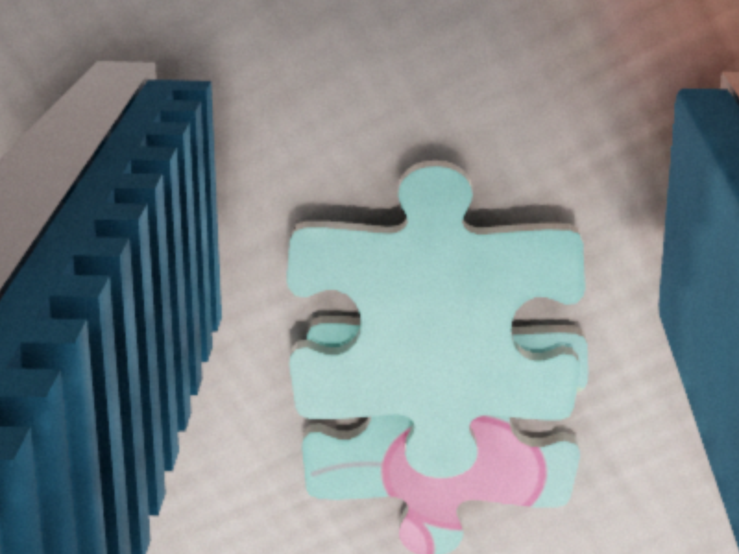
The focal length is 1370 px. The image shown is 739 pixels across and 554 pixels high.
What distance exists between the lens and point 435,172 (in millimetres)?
93

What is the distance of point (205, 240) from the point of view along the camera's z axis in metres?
0.083

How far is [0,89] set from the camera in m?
0.095

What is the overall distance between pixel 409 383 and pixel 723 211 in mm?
36

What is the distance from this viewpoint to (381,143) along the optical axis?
96 mm

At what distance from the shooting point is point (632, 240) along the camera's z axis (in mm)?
98

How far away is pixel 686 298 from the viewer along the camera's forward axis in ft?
0.261

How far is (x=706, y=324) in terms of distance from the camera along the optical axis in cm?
7.4

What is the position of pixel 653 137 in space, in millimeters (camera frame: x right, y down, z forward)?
(20, -10, 95)

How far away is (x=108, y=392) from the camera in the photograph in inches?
2.29

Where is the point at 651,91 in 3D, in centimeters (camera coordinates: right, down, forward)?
(1.9, -1.3, 9.3)

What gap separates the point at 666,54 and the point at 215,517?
50 millimetres

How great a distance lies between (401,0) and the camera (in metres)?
0.091

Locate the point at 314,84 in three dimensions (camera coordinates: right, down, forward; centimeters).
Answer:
(-0.4, -1.3, 9.4)

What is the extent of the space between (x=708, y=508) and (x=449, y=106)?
1.55 inches
